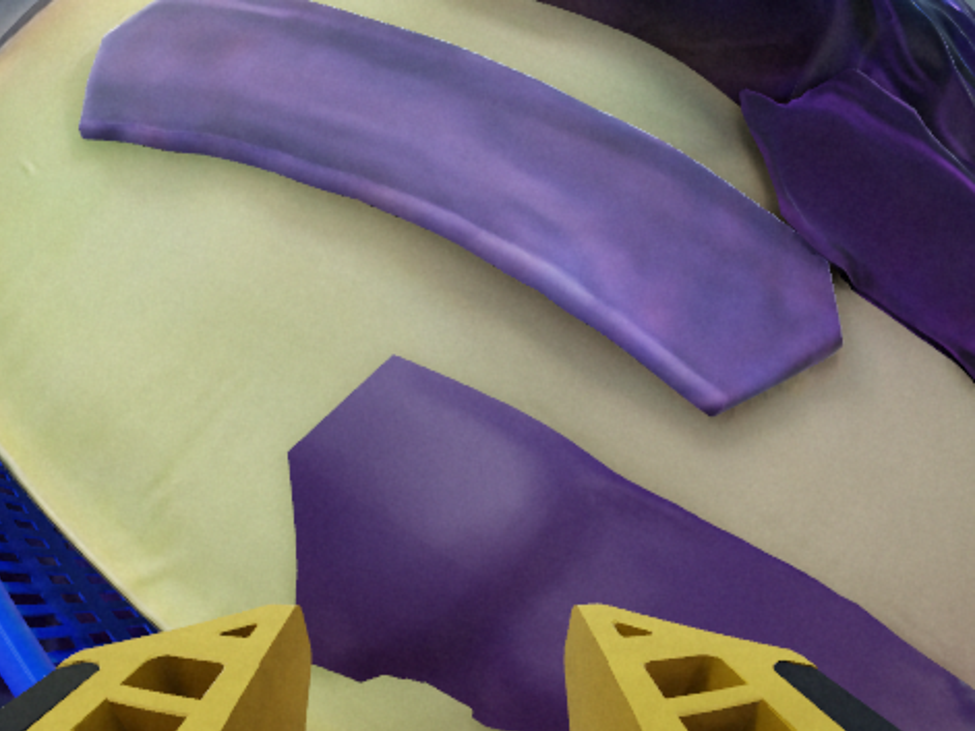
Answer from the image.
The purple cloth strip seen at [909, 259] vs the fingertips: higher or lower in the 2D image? higher
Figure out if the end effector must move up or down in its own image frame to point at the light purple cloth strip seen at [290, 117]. up
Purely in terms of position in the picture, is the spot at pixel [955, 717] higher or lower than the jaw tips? lower
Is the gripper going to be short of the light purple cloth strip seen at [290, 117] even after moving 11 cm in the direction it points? yes
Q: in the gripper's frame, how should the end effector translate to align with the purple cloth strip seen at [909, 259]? right 25.9 cm, then up 5.0 cm
